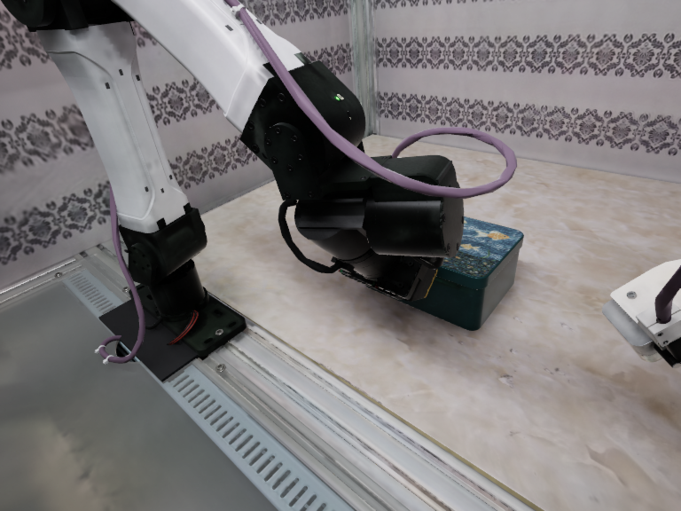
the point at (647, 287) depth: 268mm
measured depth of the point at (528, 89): 865mm
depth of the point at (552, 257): 581mm
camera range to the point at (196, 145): 831mm
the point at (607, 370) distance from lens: 413mm
